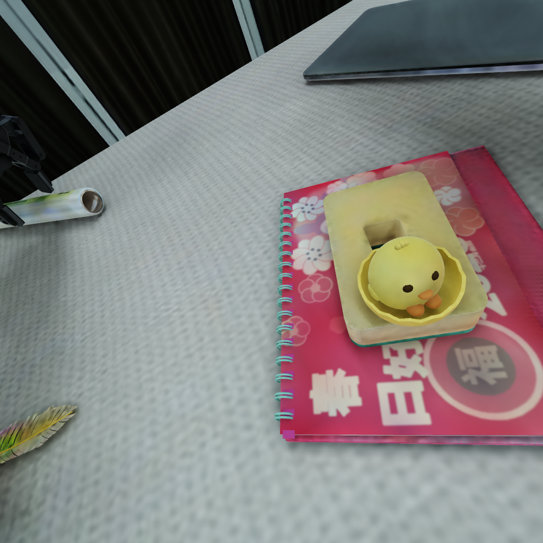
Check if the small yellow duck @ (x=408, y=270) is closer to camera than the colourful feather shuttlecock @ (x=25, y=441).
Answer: yes
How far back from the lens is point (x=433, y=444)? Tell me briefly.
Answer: 144 mm, roughly.
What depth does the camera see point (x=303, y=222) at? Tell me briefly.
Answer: 246 mm.
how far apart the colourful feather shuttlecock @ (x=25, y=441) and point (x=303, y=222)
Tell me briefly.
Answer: Around 280 mm.
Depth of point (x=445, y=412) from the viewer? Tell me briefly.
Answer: It's about 139 mm away.
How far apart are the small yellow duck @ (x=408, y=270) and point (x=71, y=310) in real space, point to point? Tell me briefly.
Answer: 332 mm
